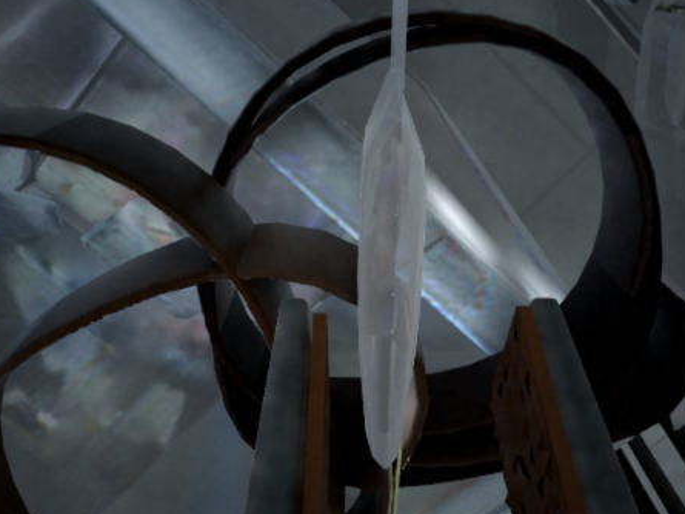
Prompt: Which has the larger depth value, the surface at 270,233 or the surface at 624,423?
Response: It would be the surface at 624,423.

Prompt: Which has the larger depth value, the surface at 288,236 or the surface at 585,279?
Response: It would be the surface at 585,279.

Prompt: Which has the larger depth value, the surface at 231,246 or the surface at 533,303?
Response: It would be the surface at 231,246.

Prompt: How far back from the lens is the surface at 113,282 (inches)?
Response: Close to 7.0 in.

